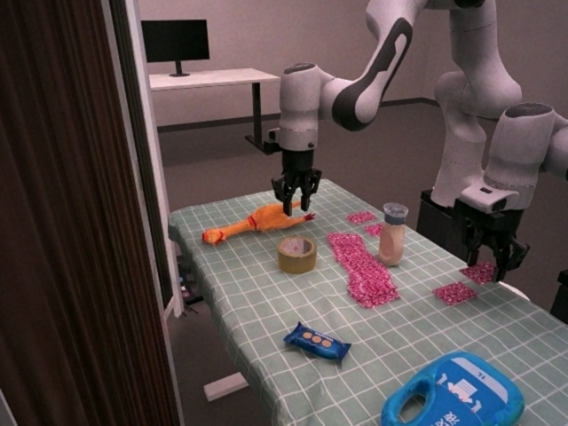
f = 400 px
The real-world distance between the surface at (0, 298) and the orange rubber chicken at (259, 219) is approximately 89.9 centimetres.
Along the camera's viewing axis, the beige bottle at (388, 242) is 98.2 centimetres out.
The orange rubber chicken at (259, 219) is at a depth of 113.5 centimetres.
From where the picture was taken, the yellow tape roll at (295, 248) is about 104.1 centimetres away.
